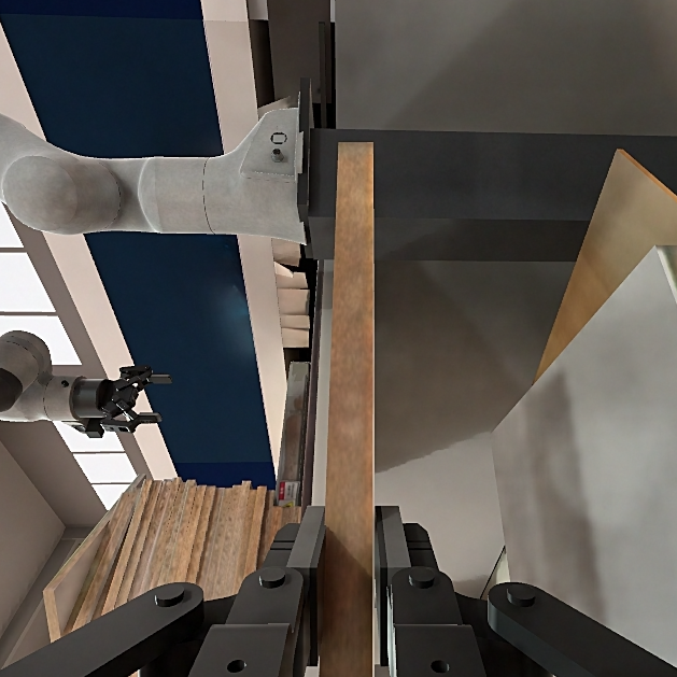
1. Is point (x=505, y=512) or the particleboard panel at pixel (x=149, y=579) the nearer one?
Point (x=505, y=512)
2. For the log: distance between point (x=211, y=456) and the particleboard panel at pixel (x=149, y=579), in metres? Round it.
1.35m
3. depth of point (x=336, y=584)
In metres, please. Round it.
0.12m
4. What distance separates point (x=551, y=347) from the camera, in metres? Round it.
0.50m
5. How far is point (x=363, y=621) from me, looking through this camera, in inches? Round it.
5in
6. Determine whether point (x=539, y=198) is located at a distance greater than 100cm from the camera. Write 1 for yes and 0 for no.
0
